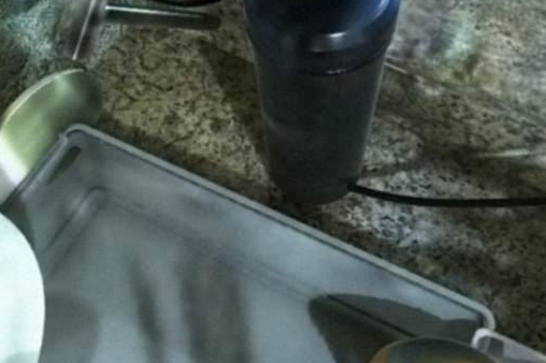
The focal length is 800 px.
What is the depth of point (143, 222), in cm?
56.8
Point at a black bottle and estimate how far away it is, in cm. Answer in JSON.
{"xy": [322, 62], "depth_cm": 43.5}
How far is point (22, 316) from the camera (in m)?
0.433
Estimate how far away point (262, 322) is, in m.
0.527
